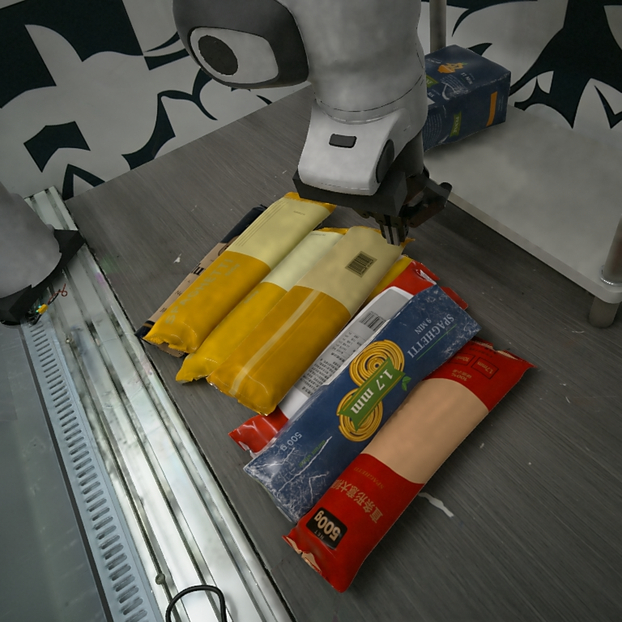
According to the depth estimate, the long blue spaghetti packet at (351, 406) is 47 centimetres from the camera.
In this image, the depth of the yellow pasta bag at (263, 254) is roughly 66 centimetres.
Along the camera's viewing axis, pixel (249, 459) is 51 centimetres out.
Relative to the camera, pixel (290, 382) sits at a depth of 51 centimetres.
